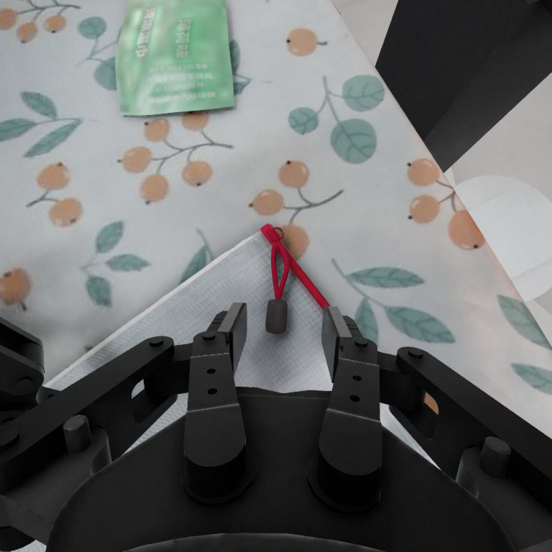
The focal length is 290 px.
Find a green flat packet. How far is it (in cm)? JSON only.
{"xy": [169, 63], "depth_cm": 21.0}
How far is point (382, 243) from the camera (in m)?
0.193
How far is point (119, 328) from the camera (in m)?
0.185
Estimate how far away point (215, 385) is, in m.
0.078
